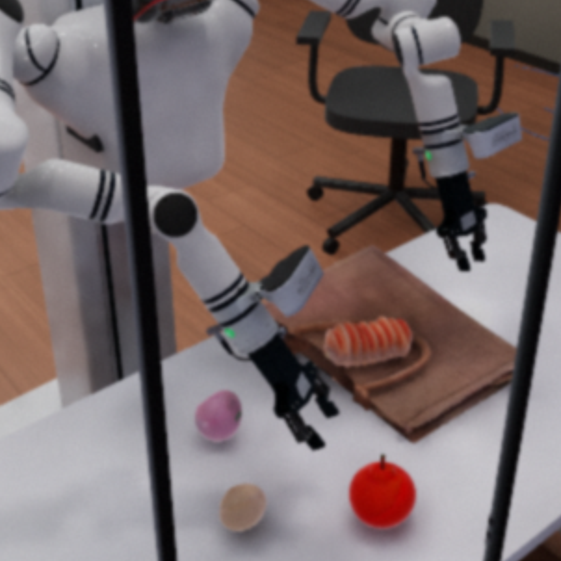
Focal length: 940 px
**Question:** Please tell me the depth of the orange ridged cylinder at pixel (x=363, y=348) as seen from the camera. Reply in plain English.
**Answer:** In camera coordinates, the orange ridged cylinder at pixel (x=363, y=348) has a depth of 4.6 feet.

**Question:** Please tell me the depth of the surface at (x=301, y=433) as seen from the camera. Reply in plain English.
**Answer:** In camera coordinates, the surface at (x=301, y=433) has a depth of 3.7 feet.

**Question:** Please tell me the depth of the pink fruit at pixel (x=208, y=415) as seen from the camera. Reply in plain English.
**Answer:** In camera coordinates, the pink fruit at pixel (x=208, y=415) has a depth of 4.2 feet.

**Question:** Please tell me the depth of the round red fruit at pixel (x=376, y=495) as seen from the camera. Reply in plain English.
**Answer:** In camera coordinates, the round red fruit at pixel (x=376, y=495) has a depth of 3.8 feet.

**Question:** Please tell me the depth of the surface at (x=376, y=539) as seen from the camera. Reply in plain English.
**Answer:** In camera coordinates, the surface at (x=376, y=539) has a depth of 3.9 feet.

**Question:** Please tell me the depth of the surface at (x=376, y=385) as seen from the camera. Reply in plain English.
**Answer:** In camera coordinates, the surface at (x=376, y=385) has a depth of 4.5 feet.

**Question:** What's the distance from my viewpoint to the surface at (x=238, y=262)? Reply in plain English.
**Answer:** From where the picture was taken, the surface at (x=238, y=262) is about 10.0 feet away.

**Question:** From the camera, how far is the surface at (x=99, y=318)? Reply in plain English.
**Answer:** By my estimate, the surface at (x=99, y=318) is 5.4 feet from the camera.

